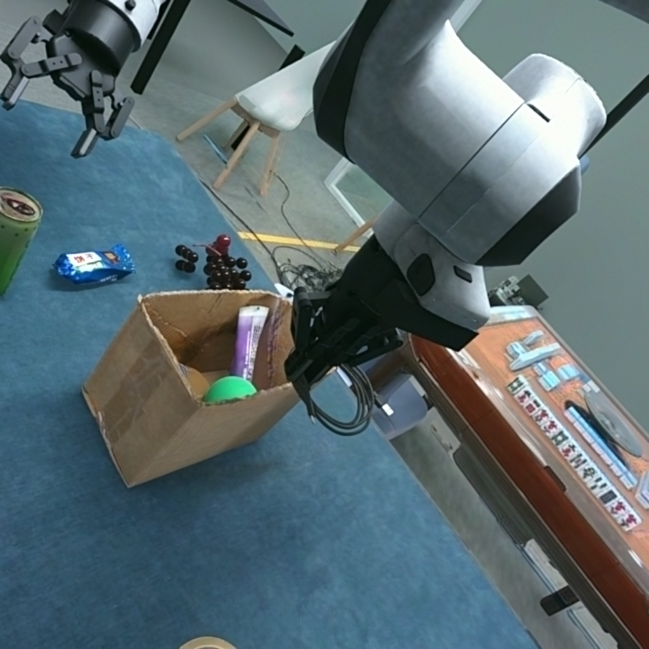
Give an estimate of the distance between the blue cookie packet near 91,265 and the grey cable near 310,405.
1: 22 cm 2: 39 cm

2: 39 cm

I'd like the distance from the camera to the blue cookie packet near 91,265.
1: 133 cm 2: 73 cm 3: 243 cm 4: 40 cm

2: 73 cm

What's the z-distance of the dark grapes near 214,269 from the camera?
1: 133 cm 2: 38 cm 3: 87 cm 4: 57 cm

3: 87 cm

